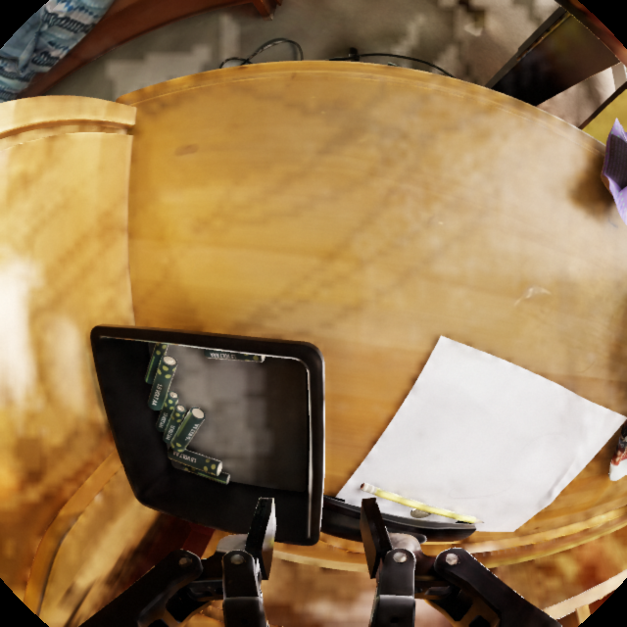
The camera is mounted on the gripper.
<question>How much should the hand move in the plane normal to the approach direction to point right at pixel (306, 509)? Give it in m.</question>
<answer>0.008m left; 0.068m down.</answer>
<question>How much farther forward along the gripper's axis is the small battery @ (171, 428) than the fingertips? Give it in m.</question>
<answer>Approx. 0.088m.</answer>
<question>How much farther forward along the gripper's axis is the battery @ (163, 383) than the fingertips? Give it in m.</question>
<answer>Approx. 0.079m.</answer>
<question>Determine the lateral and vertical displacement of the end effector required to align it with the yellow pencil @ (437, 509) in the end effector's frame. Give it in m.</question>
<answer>0.126m right; 0.108m down.</answer>
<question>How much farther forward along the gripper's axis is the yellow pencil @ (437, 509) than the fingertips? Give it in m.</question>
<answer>Approx. 0.103m.</answer>
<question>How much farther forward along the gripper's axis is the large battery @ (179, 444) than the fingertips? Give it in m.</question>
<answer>Approx. 0.085m.</answer>
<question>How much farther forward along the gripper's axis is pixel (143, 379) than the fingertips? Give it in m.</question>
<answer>Approx. 0.087m.</answer>
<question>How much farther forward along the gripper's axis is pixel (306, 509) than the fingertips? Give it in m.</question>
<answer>Approx. 0.077m.</answer>
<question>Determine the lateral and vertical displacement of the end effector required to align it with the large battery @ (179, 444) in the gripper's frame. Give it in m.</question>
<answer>0.115m left; 0.015m down.</answer>
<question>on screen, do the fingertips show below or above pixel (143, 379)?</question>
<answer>Below.</answer>
